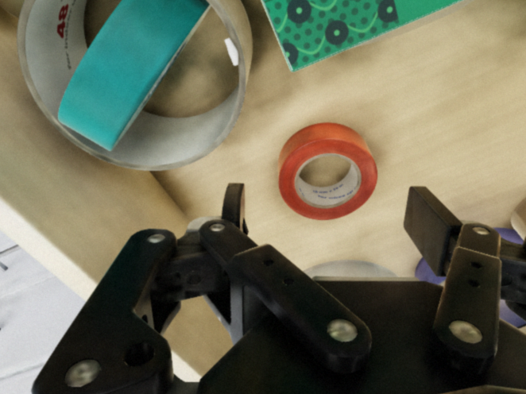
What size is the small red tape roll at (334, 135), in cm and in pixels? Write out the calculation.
Real span ~ 5.2 cm
Edge pixels: (278, 171), (377, 171)
Span in the image = 377 - 278 = 99 px
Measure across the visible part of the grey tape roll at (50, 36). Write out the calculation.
Real span ~ 8.2 cm
Edge pixels: (18, 57), (251, 57)
Span in the image = 251 - 18 = 233 px
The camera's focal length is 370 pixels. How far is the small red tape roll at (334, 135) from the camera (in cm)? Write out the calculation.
Depth = focal length * real span / span in the image = 370 * 5.2 / 99 = 19.4 cm
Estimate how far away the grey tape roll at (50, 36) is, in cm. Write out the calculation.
Depth = focal length * real span / span in the image = 370 * 8.2 / 233 = 13.0 cm
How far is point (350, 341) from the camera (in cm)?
7.2
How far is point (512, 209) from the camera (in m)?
0.237
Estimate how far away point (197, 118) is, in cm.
19.2
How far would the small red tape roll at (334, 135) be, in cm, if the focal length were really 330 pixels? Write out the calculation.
Depth = focal length * real span / span in the image = 330 * 5.2 / 99 = 17.3 cm
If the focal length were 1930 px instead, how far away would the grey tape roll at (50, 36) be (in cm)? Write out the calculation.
Depth = focal length * real span / span in the image = 1930 * 8.2 / 233 = 67.9 cm
